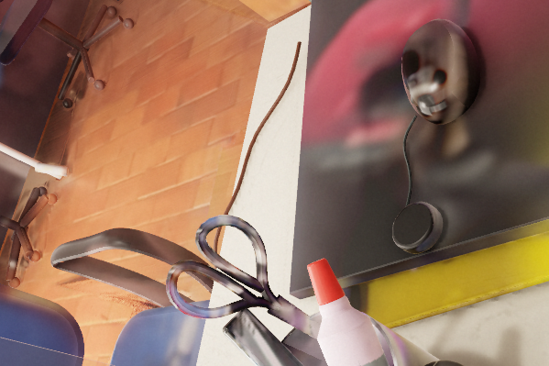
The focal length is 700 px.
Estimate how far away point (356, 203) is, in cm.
58.1
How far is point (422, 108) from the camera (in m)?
0.535
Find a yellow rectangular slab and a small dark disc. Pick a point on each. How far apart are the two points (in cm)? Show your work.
Yellow rectangular slab: at (403, 298), depth ≈ 52.3 cm
Small dark disc: at (418, 228), depth ≈ 50.0 cm
Difference across the image ≈ 5.2 cm
Depth difference = 52.3 − 50.0 = 2.3 cm
Total distance = √(difference across the image² + depth difference²) = √(5.2² + 2.3²) = 5.7 cm
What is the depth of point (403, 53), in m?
0.565
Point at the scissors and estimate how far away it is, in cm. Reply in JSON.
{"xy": [280, 309], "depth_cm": 45.5}
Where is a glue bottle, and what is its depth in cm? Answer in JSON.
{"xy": [349, 349], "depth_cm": 39.1}
